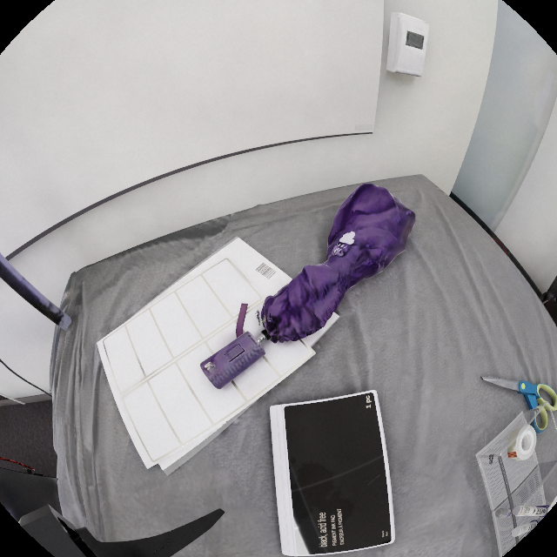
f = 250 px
distance from camera to the flat rectangular slab @ (350, 452)?
20.4 cm
Distance between pixel (212, 392) and the purple umbrella @ (287, 316) please
13.3 cm
closer to camera: the purple umbrella @ (287, 316) or pixel (171, 288)?
The purple umbrella @ (287, 316)
Straight-line distance, the flat rectangular slab @ (350, 452) to pixel (361, 239)?
27.1 cm
What depth would a depth sensor at the camera report for pixel (485, 403)?
22.7 cm
Any idea how far pixel (213, 92) is from pixel (485, 403)?
59.3 cm
I want to know how far pixel (361, 239) is from the camera.
33.1 cm
